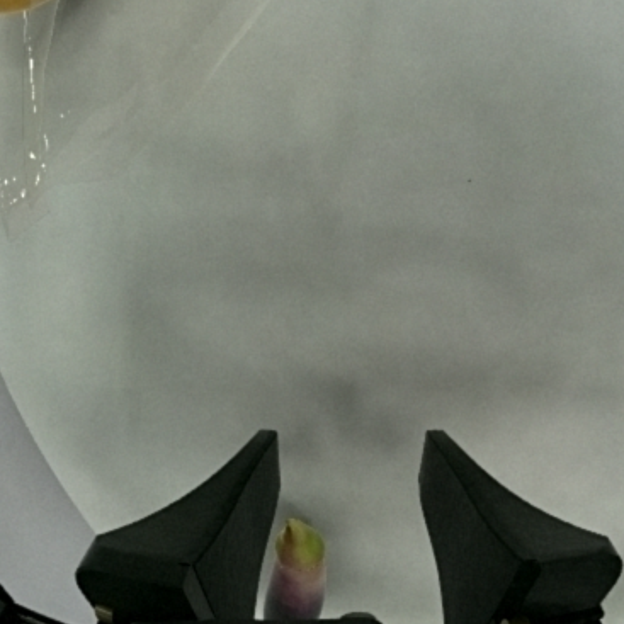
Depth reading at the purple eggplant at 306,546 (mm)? 179 mm
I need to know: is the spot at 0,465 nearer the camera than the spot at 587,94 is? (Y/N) N
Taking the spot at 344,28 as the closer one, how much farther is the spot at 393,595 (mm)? 114 mm
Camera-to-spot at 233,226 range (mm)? 155 mm
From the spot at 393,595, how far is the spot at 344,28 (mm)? 333 mm
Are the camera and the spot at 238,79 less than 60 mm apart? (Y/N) N
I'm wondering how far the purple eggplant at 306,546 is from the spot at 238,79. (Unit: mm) 222 mm
